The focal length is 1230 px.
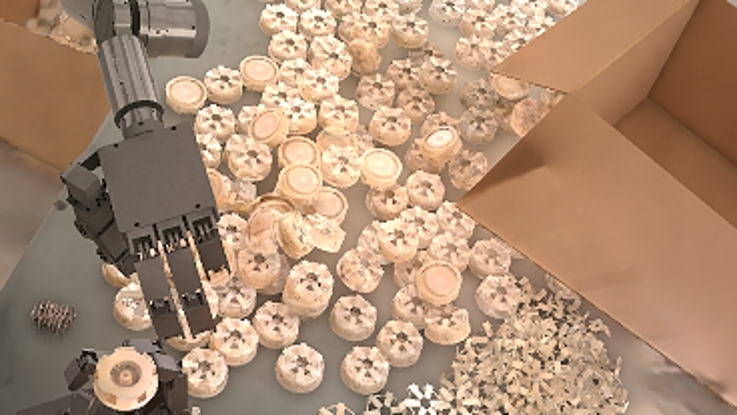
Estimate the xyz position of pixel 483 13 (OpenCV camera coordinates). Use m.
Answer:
(0.204, -0.344, 2.173)

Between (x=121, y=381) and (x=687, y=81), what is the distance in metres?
1.204

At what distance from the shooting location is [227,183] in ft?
5.721

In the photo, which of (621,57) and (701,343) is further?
(621,57)

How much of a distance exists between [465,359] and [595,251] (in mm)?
241

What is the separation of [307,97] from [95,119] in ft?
2.343

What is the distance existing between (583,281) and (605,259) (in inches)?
1.84

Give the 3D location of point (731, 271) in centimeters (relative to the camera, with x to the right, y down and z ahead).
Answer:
(46.6, 8.2, 158.9)

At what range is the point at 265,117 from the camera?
1853 mm

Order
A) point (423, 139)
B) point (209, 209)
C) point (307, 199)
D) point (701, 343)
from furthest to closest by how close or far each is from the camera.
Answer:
1. point (423, 139)
2. point (307, 199)
3. point (701, 343)
4. point (209, 209)

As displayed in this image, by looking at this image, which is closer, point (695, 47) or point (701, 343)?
point (701, 343)

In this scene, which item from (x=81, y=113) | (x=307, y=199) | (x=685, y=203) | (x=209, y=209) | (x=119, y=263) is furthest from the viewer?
(x=81, y=113)

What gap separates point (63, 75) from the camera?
2420mm

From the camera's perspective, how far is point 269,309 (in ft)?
5.513

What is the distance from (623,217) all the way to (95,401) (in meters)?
0.740

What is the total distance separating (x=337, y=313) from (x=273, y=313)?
9.0 cm

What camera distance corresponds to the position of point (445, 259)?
1.804 m

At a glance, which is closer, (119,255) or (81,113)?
(119,255)

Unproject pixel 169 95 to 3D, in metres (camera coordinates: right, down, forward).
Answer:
(-0.308, -0.173, 1.889)

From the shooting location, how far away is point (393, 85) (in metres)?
2.010

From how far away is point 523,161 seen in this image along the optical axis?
5.431 ft

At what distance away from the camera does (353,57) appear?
2.004 m

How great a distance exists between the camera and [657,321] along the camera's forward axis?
153.6 centimetres
